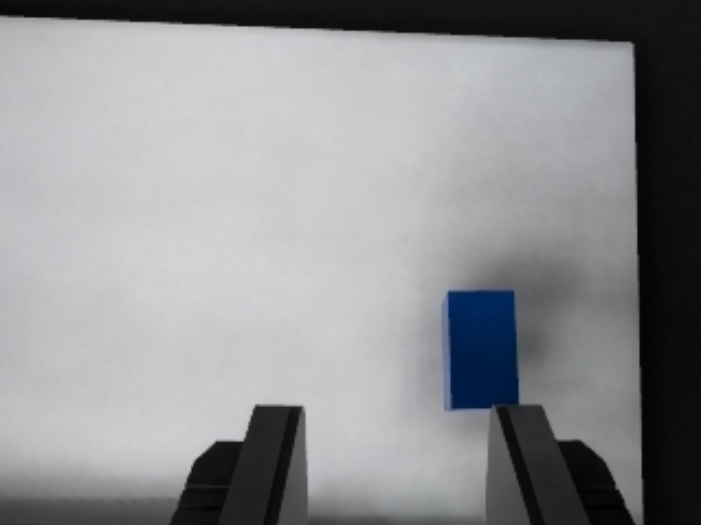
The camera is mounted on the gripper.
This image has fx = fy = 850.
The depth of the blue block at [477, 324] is 15.1 cm.
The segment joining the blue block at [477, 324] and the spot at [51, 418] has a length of 9.1 cm.
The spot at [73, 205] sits 18.6 cm from the camera.
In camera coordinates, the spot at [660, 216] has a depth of 18.8 cm.
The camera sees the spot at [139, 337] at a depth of 18.0 cm.
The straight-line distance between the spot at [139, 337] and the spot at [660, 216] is 11.7 cm.
